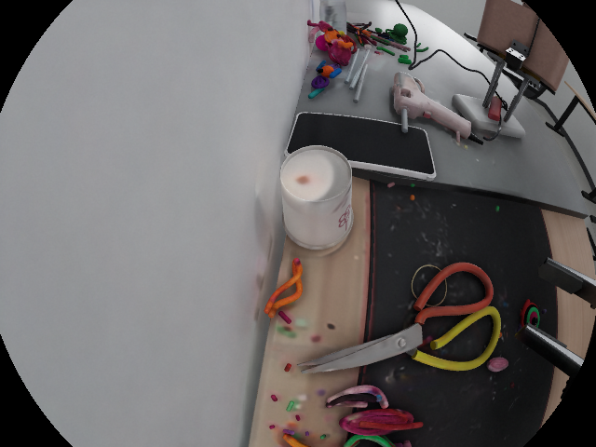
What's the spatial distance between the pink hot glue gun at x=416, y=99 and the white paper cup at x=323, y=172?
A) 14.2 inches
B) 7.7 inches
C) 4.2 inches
B)

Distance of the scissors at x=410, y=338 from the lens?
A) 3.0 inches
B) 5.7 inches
B)

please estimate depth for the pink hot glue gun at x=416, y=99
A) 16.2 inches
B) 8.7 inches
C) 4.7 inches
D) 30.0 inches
B)

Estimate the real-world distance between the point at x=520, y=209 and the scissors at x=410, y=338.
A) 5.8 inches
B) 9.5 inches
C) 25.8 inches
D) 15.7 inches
B)

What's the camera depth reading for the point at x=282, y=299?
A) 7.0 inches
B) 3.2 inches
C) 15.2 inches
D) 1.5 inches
A)

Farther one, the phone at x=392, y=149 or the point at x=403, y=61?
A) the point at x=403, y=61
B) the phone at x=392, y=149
A)

